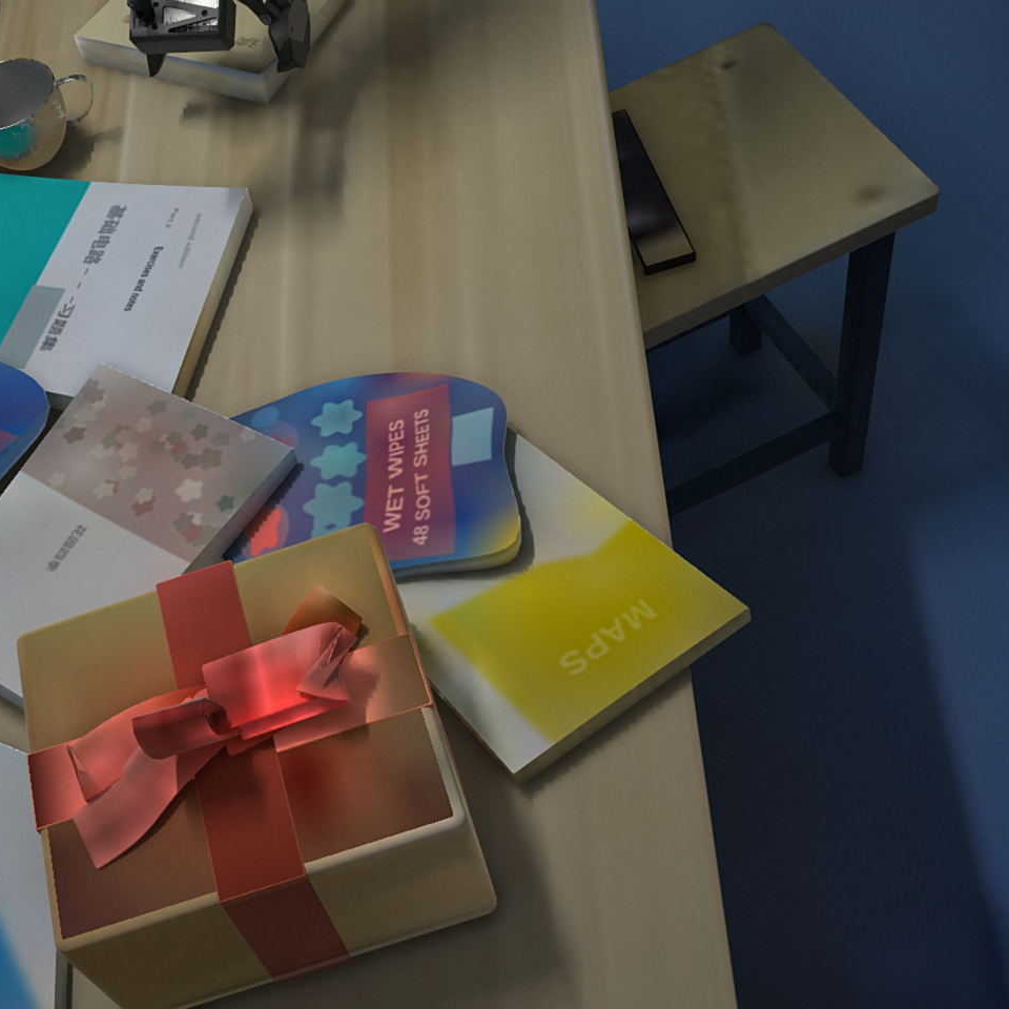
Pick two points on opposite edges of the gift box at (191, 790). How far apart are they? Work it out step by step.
Physical size ≈ 20.0 cm
Edge pixels: (41, 838), (439, 713)
Size in the image = √((439 - 41)² + (838 - 713)²) = 417 px
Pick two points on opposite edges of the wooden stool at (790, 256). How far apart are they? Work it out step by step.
Physical size ≈ 44.9 cm
Edge pixels: (757, 23), (817, 446)
Size in the image = √((817 - 757)² + (446 - 23)²) = 427 px
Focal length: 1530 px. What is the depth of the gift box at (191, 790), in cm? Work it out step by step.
Depth = focal length · physical size / size in the image = 1530 · 20.0 / 417 = 73.4 cm
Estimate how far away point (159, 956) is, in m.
0.728
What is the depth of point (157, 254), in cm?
108.6
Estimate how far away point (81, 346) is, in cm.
105.1
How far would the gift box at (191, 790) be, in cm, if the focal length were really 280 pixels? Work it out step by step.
Depth = focal length · physical size / size in the image = 280 · 20.0 / 417 = 13.4 cm
